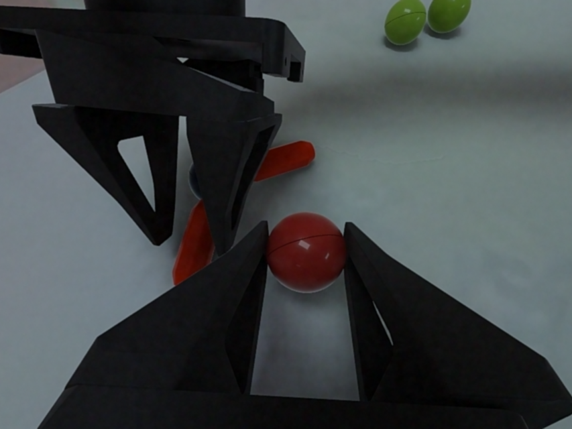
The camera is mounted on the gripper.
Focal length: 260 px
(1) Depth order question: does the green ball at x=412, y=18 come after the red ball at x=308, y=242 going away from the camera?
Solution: yes
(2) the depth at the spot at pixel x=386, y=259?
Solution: approximately 76 mm
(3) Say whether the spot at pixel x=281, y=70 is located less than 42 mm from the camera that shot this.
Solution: no
